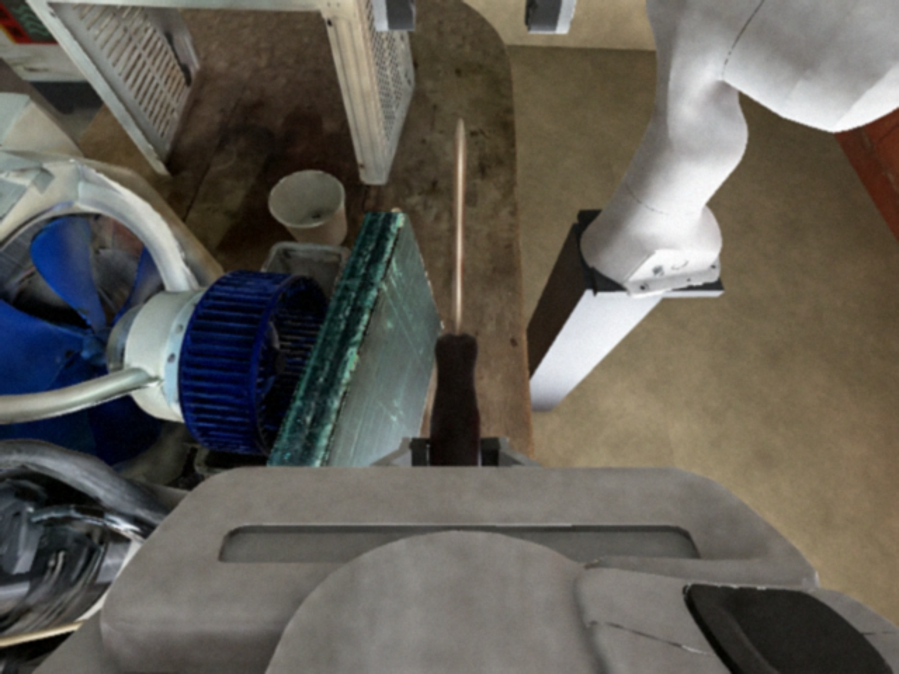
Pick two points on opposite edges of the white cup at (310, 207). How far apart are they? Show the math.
Physical size ≈ 11.5 cm
Edge pixels: (269, 207), (344, 207)
Size in pixels = 344 - 269 = 75 px
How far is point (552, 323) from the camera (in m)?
0.815
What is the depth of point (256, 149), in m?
0.751
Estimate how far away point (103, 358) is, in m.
0.387
